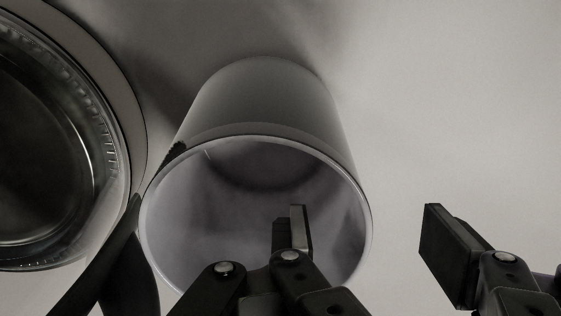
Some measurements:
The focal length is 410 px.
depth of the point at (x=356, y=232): 17 cm
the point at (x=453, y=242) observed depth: 13 cm
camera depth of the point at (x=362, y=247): 16 cm
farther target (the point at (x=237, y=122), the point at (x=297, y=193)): the point at (x=297, y=193)
